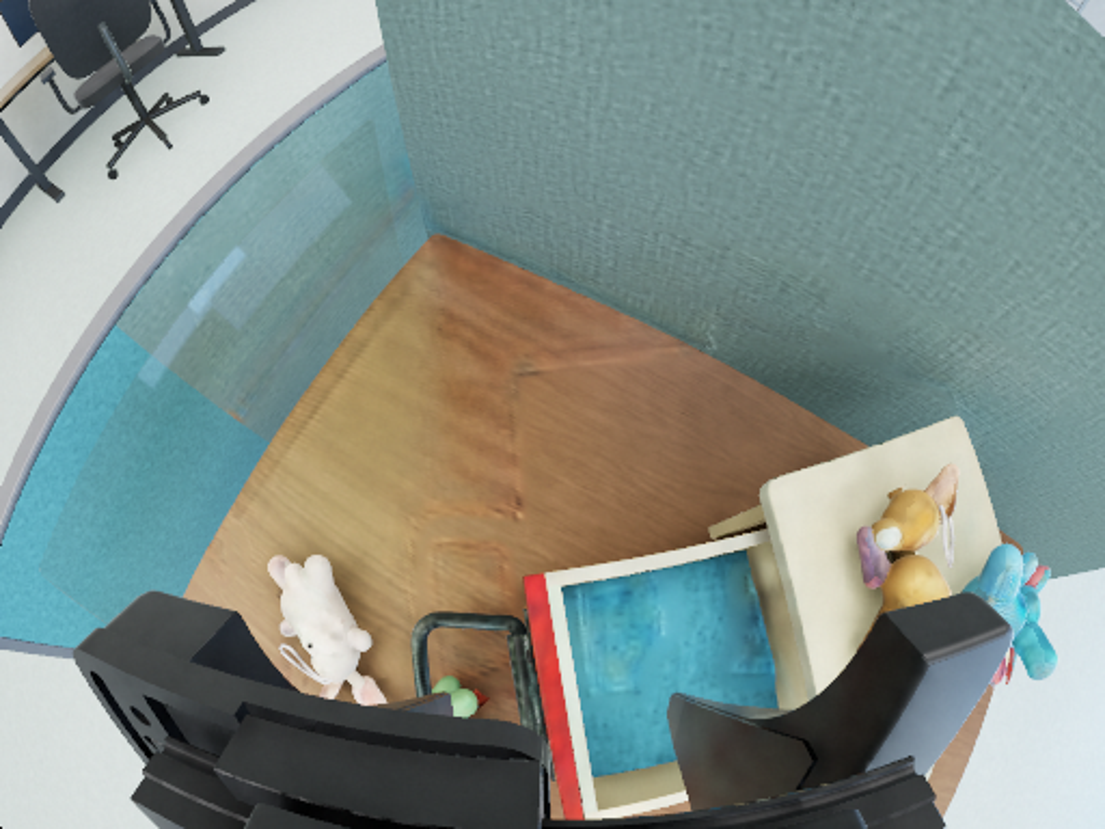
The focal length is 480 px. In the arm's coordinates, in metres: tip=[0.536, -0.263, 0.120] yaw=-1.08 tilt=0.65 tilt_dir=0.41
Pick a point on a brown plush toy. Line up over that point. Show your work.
Brown plush toy: pixel (922, 583)
Where the gripper would land: (555, 686)
Error right in the image ≈ 0.145 m
Error up in the image ≈ 0.029 m
Image right, in the arm's axes = (cos(yaw), sin(yaw)) = (cos(-1.08), sin(-1.08)) = (0.471, -0.882)
Image up, in the arm's axes = (-sin(yaw), cos(yaw)) = (0.882, 0.471)
Move = error right * image right + error up * image up = 0.145 * (0.471, -0.882) + 0.029 * (0.882, 0.471) = (0.094, -0.114) m
Target = tip + move = (0.536, -0.263) + (0.094, -0.114) = (0.630, -0.377) m
Distance to move = sqrt(0.094^2 + (-0.114)^2) = 0.148 m
Already lined up (within 0.02 m)? 0.148 >= 0.02, so no
